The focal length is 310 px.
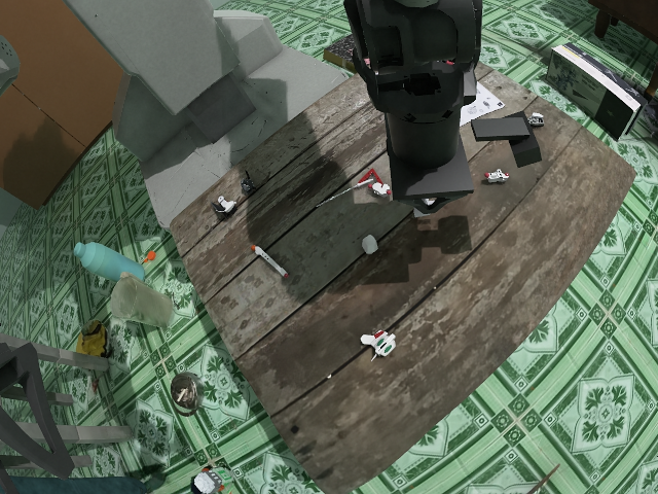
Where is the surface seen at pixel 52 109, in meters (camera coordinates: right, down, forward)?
(-1.456, -0.724, 1.076)

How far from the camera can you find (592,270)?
1.688 ft

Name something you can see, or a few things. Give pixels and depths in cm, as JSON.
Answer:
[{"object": "teal bottle", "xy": [94, 252], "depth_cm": 68.7}, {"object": "grey chair", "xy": [114, 432], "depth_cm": 61.0}, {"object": "plastic pitcher", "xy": [129, 303], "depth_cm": 72.7}, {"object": "small brick robot toy", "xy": [207, 484], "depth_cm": 48.9}, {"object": "yellow cloth", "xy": [93, 341], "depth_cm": 77.8}]

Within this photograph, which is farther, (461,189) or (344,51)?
(344,51)

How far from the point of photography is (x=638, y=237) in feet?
1.614

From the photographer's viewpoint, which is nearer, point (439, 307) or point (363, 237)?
point (439, 307)

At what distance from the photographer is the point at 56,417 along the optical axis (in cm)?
77.4

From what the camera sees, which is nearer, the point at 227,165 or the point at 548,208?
the point at 548,208

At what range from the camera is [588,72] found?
557 millimetres

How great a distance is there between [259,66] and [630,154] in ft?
3.468

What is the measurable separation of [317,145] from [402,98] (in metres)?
0.290

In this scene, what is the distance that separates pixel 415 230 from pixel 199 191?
419mm

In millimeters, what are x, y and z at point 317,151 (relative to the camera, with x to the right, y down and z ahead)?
(-18, -144, 460)

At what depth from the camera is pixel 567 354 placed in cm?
47.5

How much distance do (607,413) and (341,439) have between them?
1.900ft

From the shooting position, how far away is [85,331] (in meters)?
0.807

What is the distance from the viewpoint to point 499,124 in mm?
219

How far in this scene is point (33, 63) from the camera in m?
0.838
